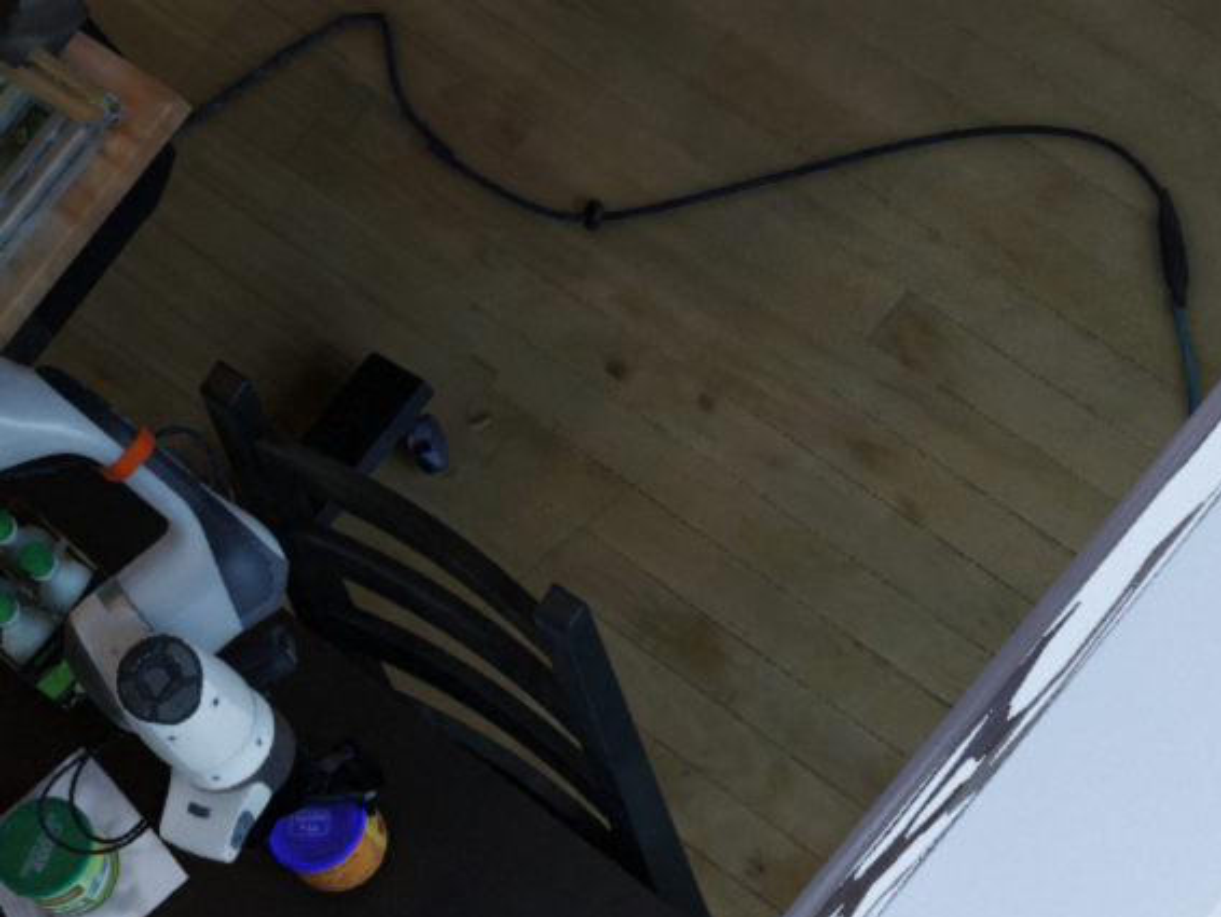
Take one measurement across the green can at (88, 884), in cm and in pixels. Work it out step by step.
Physical size ≈ 7.2 cm
Edge pixels: (45, 914), (118, 865)
Apparent size = √((118 - 45)² + (914 - 865)²) = 88 px
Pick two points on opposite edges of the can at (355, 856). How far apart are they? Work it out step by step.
Physical size ≈ 7.4 cm
Edge pixels: (315, 886), (388, 833)
Apparent size = √((388 - 315)² + (886 - 833)²) = 90 px
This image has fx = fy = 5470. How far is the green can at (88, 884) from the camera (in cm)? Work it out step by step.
Distance from the camera = focal length × physical size / apparent size = 5470 × 7.2 / 88 = 447.5 cm
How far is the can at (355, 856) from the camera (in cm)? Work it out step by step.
Distance from the camera = focal length × physical size / apparent size = 5470 × 7.4 / 90 = 449.8 cm
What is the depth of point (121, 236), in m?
4.914
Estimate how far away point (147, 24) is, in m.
5.784
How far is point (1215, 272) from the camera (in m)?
5.316
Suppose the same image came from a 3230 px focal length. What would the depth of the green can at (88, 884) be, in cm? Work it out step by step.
Distance from the camera = focal length × physical size / apparent size = 3230 × 7.2 / 88 = 264.3 cm
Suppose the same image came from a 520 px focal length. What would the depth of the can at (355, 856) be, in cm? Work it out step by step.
Distance from the camera = focal length × physical size / apparent size = 520 × 7.4 / 90 = 42.8 cm
